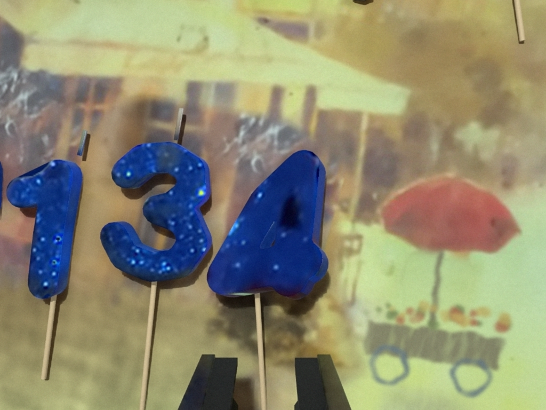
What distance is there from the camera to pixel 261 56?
7.84 inches

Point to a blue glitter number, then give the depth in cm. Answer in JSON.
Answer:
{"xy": [55, 186], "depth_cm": 19.7}

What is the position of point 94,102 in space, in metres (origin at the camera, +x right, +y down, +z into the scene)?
(-0.072, -0.041, 0.205)

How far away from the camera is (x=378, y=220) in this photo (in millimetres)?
196

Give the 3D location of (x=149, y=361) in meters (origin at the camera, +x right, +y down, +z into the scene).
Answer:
(-0.049, 0.062, 0.201)

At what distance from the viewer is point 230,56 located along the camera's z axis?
0.657 feet

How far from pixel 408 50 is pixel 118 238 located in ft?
0.432

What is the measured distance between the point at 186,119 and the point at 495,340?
0.145m

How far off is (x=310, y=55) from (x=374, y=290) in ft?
0.308

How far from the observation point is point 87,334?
20.6 centimetres

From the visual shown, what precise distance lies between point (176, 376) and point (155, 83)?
11.7cm

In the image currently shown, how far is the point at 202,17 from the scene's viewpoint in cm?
20.1

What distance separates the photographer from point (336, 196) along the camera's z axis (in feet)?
0.647

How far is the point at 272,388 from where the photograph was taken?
20.0cm

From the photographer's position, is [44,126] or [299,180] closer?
[299,180]

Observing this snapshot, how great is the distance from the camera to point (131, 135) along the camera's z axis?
0.668ft
